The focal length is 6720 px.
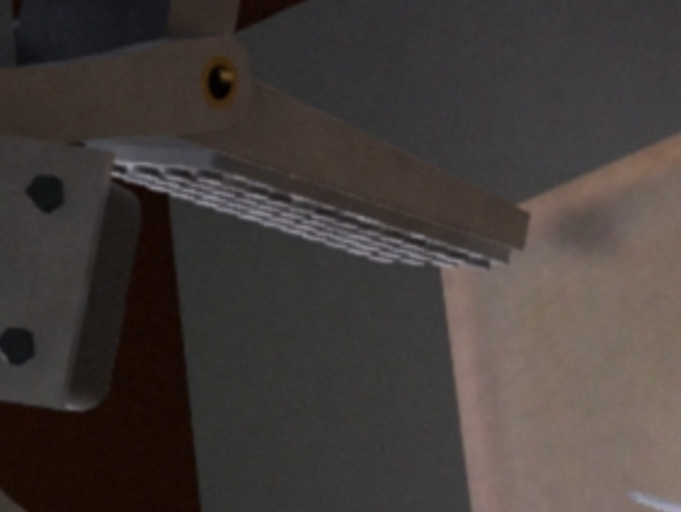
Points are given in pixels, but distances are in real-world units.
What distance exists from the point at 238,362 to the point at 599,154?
0.458 ft

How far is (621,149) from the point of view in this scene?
1911 millimetres

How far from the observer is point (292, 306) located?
1.979 meters

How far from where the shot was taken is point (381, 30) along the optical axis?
6.507ft

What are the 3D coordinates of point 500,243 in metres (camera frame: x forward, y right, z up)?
(0.805, 0.019, 0.001)

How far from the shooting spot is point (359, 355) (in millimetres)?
1956

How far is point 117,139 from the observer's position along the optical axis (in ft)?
2.542

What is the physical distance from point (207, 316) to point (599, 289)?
1.002m

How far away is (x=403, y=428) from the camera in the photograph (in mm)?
1938

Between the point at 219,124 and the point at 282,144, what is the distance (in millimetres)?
16

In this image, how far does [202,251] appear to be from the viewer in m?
2.008

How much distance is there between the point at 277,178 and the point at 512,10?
117.8 cm

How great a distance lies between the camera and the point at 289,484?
6.435 feet

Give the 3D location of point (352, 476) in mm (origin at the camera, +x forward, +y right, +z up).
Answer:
(1946, 4, -64)

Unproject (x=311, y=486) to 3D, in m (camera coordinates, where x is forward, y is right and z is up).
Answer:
(1.956, -0.008, -0.067)

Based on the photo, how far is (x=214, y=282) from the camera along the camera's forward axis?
6.566 feet
